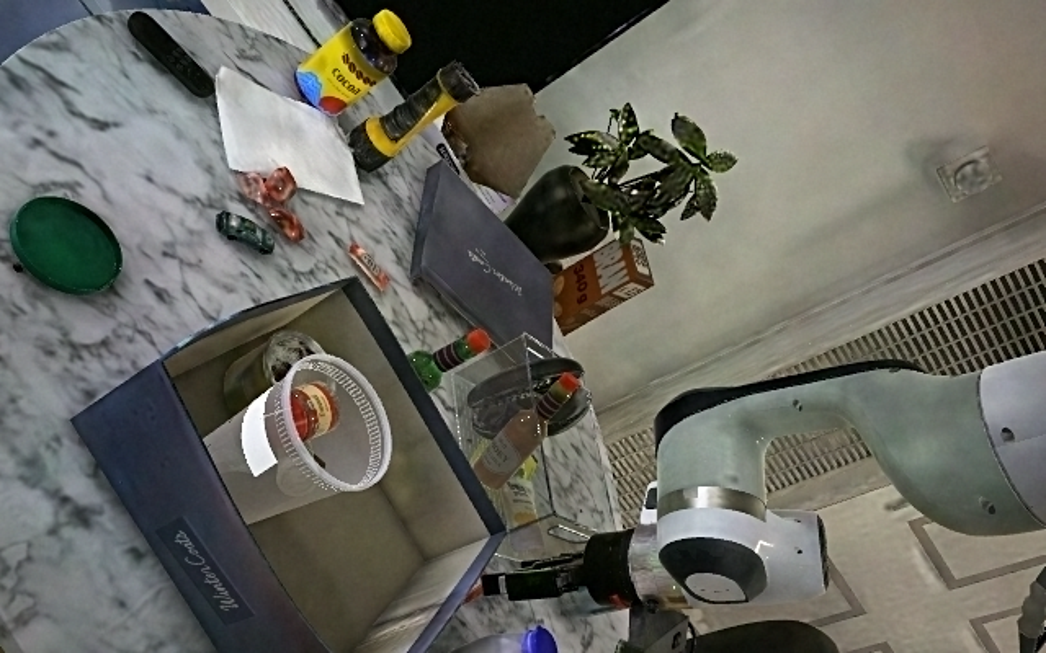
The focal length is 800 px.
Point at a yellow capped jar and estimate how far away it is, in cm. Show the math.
Location: (342, 77)
Edges: (304, 100), (380, 40)
Apparent span = sqrt((380 - 304)**2 + (100 - 40)**2) = 97 px
True span ~ 13.5 cm
Depth = focal length * true span / apparent span = 800 * 13.5 / 97 = 111.3 cm
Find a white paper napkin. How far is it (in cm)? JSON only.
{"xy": [257, 142], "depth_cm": 96.0}
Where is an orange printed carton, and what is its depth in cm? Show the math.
Location: (633, 275)
Edges: (585, 257), (612, 306)
Apparent span = sqrt((612 - 585)**2 + (306 - 257)**2) = 56 px
True span ~ 10.9 cm
Depth = focal length * true span / apparent span = 800 * 10.9 / 56 = 155.7 cm
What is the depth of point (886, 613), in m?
2.38
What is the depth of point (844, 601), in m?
2.39
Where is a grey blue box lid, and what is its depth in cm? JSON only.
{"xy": [520, 296], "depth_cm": 132.5}
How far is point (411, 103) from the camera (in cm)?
108.3
